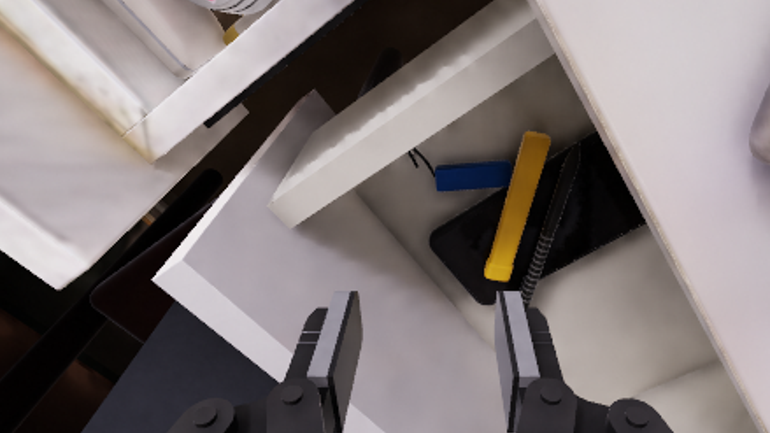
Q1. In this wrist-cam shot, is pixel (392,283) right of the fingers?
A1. no

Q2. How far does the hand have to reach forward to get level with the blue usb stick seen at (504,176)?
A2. 17.1 cm

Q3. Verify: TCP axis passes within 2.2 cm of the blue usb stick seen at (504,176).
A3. no

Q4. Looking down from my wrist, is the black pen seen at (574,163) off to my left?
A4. no

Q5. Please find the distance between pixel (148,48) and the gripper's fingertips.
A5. 19.5 cm

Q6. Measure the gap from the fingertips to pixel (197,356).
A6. 22.2 cm

